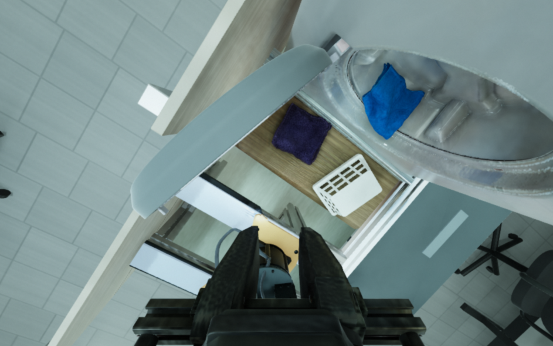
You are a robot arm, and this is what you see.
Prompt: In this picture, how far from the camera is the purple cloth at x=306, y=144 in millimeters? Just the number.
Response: 439

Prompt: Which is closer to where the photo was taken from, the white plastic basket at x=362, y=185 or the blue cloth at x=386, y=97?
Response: blue cloth

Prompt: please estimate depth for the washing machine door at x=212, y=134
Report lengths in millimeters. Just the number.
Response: 104

